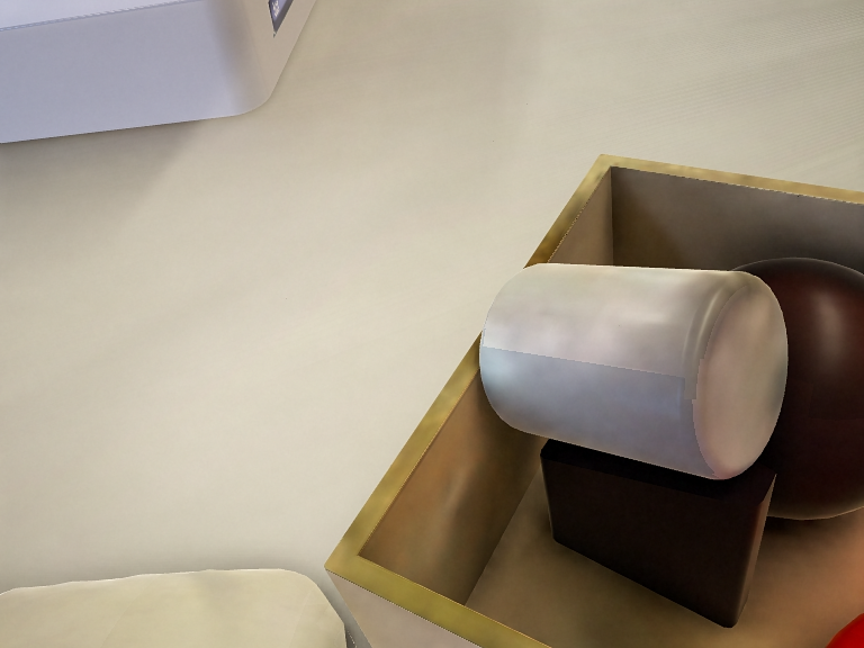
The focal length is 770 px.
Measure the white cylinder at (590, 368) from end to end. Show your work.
Actual size ≈ 5.4 cm
Edges: (479, 364), (786, 377)
Size in the image = √((786 - 479)² + (377 - 364)²) = 307 px
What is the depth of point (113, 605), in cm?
17.2
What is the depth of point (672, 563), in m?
0.156
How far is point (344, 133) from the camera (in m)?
0.340
